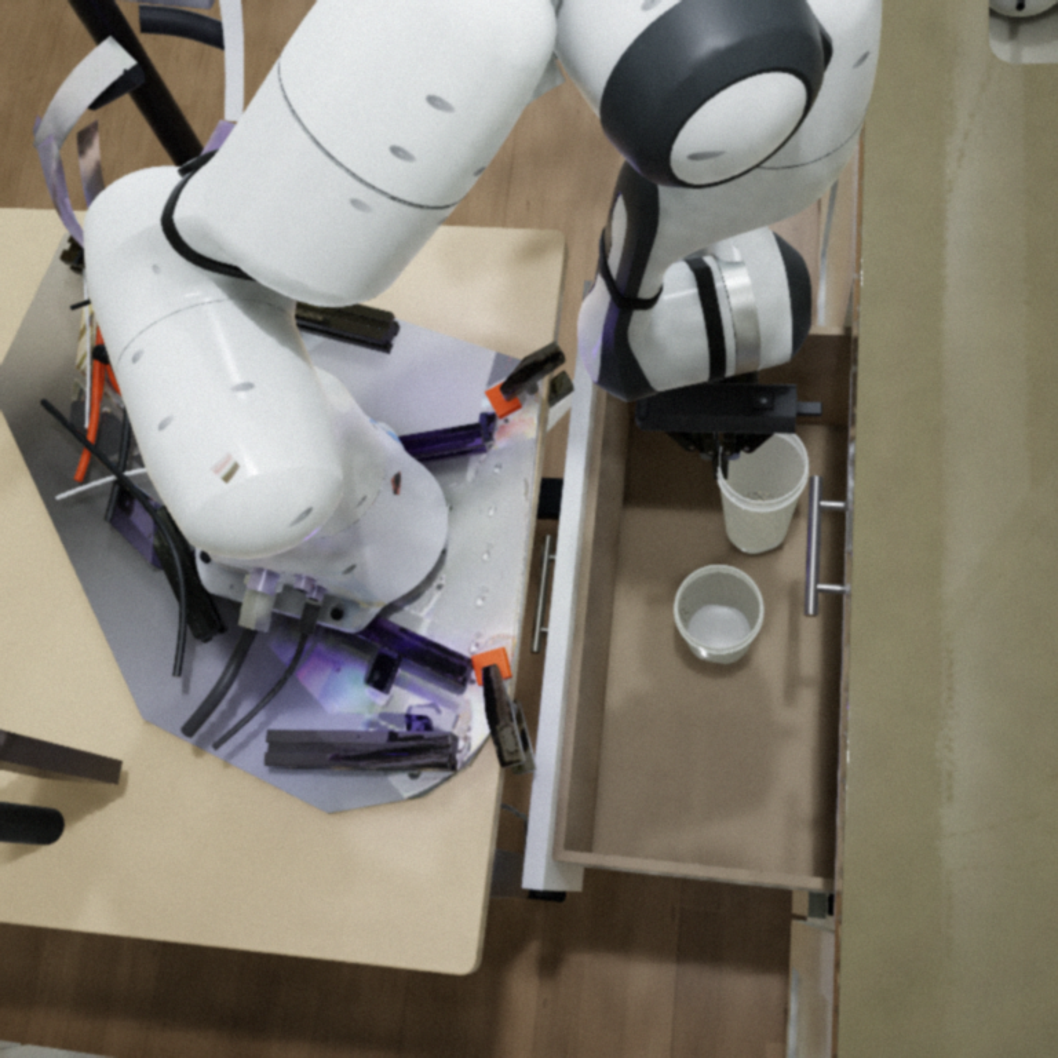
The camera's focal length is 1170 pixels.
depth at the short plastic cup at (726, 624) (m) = 1.32
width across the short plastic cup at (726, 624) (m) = 0.09
